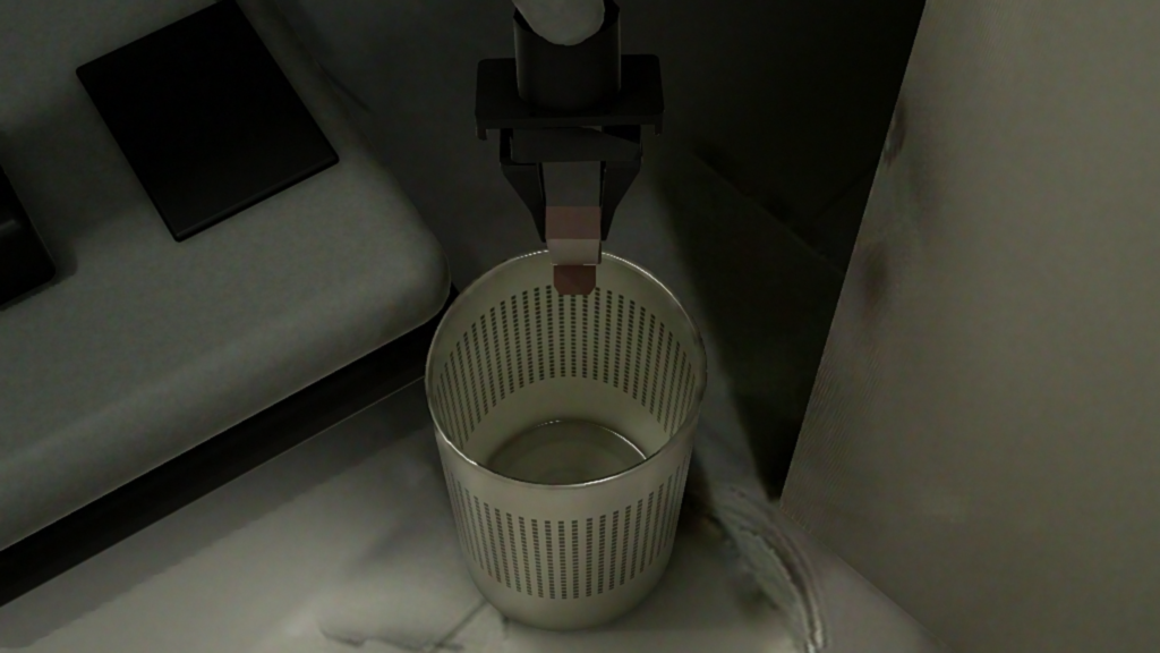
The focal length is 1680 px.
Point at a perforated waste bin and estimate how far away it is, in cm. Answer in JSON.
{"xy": [553, 430], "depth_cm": 150.3}
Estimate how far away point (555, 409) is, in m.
1.49
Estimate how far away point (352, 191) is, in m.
1.38
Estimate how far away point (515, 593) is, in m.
1.35
